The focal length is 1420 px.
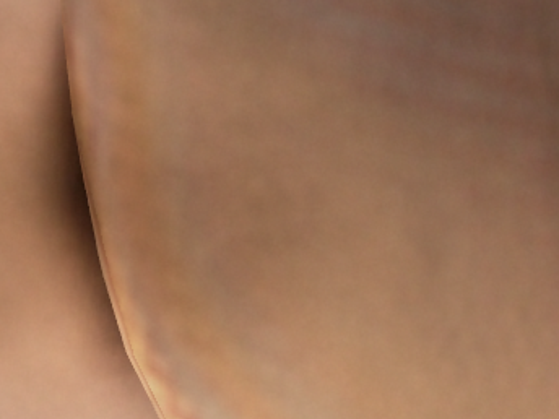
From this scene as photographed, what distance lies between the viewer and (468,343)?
0.085 metres

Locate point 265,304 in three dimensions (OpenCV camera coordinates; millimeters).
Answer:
(-1, 6, 86)

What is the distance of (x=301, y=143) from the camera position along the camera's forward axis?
0.081 meters

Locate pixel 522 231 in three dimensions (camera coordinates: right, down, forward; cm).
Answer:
(1.4, 0.1, 8.4)

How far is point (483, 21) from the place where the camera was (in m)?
0.079

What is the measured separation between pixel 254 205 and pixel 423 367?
0.56 inches

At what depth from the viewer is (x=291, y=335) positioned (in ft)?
0.283

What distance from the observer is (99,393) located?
102 mm

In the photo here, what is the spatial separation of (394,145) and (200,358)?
2.0 cm

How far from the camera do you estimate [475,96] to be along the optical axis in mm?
80

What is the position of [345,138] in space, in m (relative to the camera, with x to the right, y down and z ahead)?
(0.004, -0.004, 0.080)

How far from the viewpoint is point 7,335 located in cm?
9.6

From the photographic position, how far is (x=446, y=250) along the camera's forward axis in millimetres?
82

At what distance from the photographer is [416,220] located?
0.081 metres
